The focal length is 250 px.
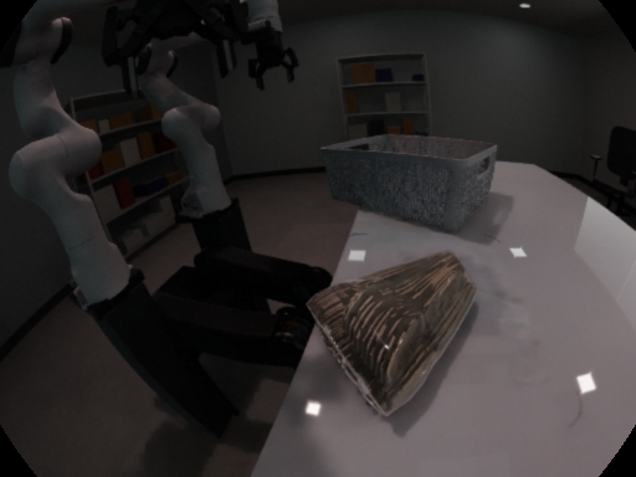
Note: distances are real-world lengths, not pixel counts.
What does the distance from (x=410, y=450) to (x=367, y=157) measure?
0.466 metres

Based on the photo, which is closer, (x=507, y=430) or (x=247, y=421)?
(x=507, y=430)

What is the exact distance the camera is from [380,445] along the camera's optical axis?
142 millimetres

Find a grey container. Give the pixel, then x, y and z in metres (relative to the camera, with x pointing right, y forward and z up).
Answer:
(403,172), at (0.152, 0.427, 0.119)

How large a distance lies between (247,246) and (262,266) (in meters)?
0.268

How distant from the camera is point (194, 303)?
2.021 feet

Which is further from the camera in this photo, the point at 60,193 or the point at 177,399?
the point at 177,399

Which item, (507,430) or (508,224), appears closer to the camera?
(507,430)

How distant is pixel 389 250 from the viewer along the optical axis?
1.266ft

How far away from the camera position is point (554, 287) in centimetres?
23.4

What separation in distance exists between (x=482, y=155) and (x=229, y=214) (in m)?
0.801

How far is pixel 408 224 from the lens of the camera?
0.457 metres

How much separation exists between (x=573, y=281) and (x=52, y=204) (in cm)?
91.1

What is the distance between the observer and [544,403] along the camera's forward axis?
0.123 metres

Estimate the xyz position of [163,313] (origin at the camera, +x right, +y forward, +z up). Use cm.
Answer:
(-41.6, 57.4, -20.2)

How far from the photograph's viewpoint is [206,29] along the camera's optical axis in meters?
0.174

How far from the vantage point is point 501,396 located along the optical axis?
0.147 m

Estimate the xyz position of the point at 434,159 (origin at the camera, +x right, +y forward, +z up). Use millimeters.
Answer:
(188, 368, 128)
